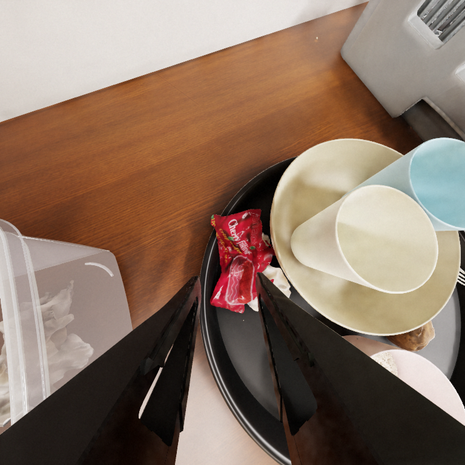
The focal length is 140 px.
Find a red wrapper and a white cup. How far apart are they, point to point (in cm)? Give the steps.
Red wrapper: at (236, 272), depth ≈ 15.5 cm
White cup: at (366, 241), depth ≈ 13.7 cm
Gap in the image plane ≈ 13.7 cm
Depth gap = 15.5 - 13.7 = 1.8 cm
Distance = √(gap in the image plane² + depth gap²) = √(13.7² + 1.8²) = 13.8 cm
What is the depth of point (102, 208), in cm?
17.4
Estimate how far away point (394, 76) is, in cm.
21.1
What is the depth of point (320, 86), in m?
0.23
